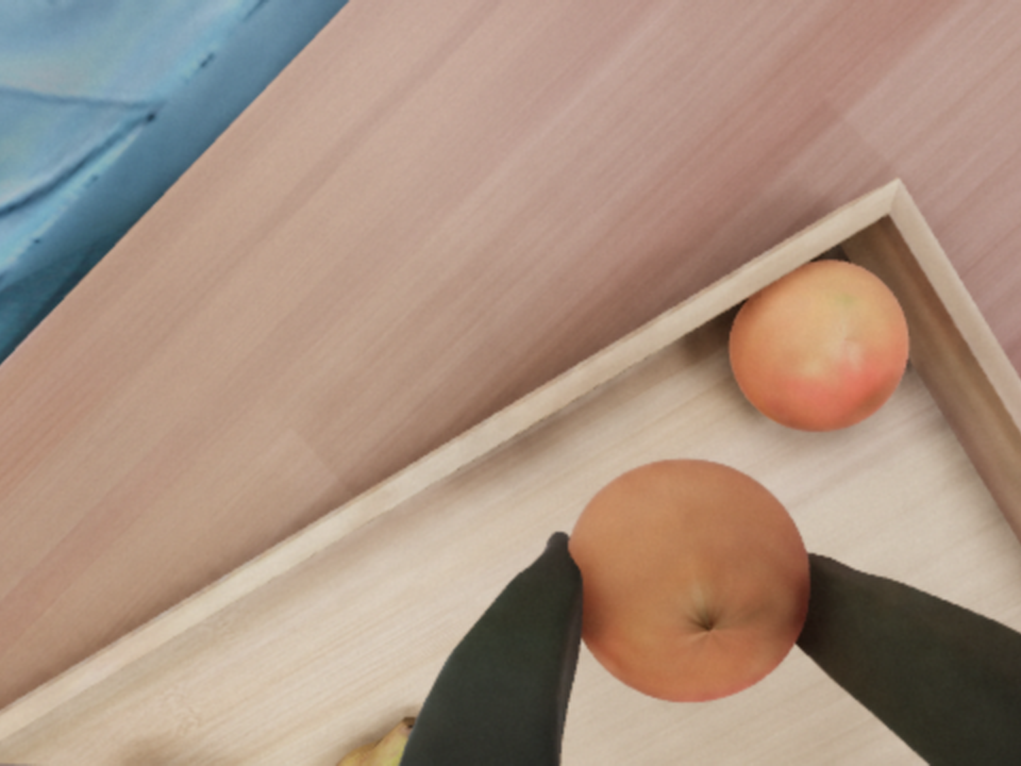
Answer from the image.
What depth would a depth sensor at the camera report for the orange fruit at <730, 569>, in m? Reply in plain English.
Looking through the camera, the orange fruit at <730, 569> is about 0.113 m away.

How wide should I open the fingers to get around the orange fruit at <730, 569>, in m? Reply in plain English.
The orange fruit at <730, 569> is approximately 0.046 m in width.

